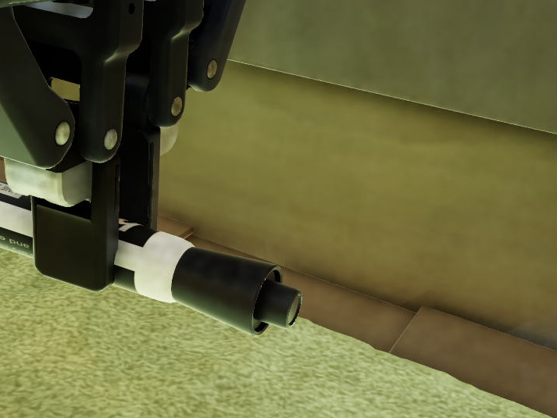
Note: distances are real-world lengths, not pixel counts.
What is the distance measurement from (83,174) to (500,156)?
5.65 inches

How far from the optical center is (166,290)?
0.649 feet

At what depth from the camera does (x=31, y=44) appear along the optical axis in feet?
0.59

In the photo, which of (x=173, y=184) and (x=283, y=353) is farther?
(x=173, y=184)

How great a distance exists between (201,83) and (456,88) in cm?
8.7

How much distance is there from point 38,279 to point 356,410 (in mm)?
124

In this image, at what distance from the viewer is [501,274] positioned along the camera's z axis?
282 millimetres

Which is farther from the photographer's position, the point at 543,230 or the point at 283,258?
the point at 283,258

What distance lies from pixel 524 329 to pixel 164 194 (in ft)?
0.52

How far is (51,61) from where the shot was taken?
185 millimetres

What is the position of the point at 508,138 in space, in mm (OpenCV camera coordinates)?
(75, -23, 260)

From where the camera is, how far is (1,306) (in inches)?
10.38

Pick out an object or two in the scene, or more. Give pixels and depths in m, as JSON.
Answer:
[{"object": "black marker", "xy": [158, 254], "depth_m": 0.198}]

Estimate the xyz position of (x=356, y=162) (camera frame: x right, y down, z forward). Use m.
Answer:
(0.029, -0.017, 0.291)

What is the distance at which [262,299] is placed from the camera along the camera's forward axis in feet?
0.63

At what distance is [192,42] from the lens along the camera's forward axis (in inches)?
8.49

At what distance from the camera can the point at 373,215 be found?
11.66 inches
